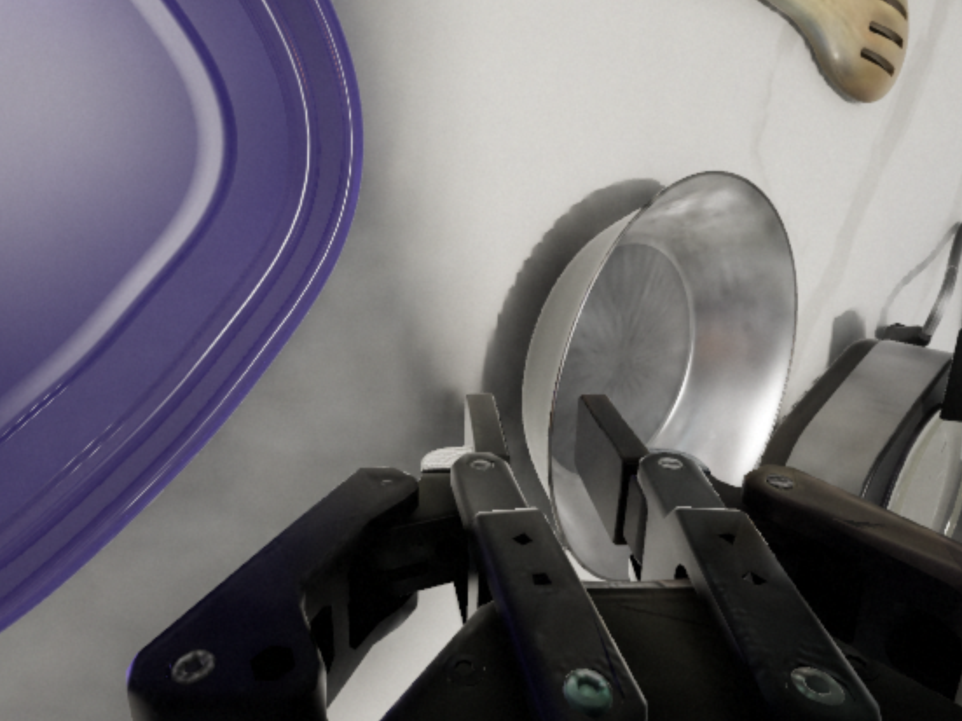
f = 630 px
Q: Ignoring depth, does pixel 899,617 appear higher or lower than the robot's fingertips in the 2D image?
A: lower
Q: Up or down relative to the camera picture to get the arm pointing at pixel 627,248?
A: up
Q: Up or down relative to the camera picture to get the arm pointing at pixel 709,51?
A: up
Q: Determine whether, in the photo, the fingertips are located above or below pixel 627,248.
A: below
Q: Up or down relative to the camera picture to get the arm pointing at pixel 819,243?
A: up
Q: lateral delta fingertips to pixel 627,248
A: right by 39mm
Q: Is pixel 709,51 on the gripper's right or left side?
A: right
